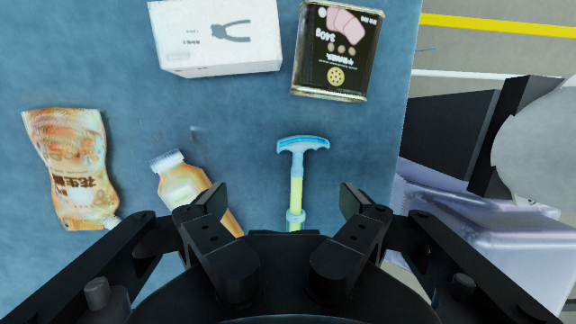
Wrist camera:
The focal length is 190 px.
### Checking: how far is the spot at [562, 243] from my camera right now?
The distance between the camera and the spot at [562, 243] comes out to 30.9 centimetres.

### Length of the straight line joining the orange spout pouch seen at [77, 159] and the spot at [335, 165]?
The distance of the orange spout pouch seen at [77, 159] from the spot at [335, 165] is about 35.9 centimetres.

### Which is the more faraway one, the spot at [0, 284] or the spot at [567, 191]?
Between the spot at [0, 284] and the spot at [567, 191], the one lying at greater depth is the spot at [0, 284].

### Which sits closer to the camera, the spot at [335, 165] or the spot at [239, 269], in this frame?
Of the spot at [335, 165] and the spot at [239, 269], the shallower in depth is the spot at [239, 269].

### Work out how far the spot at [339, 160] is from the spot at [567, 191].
distance from the spot at [339, 160] to the spot at [567, 191] is roughly 25.3 centimetres

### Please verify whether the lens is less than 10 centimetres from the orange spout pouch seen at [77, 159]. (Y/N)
N

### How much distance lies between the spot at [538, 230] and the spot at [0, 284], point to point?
The real-world distance between the spot at [538, 230] and the spot at [0, 284] is approximately 92.5 centimetres.

